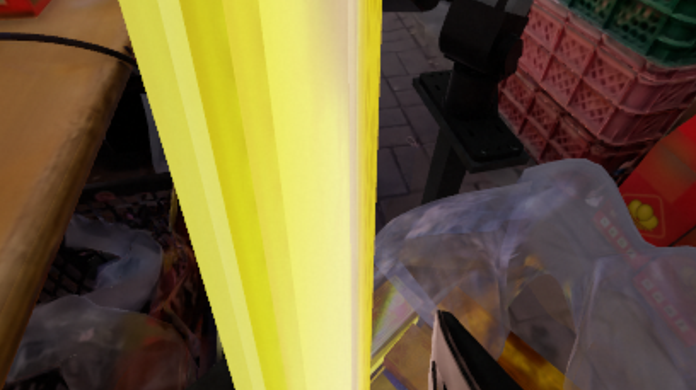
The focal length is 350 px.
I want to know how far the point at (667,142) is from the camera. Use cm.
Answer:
It's roughly 60.3 cm from the lens.
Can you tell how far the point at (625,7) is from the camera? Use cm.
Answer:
Roughly 60.9 cm from the viewpoint.
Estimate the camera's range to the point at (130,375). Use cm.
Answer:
Around 47.3 cm.
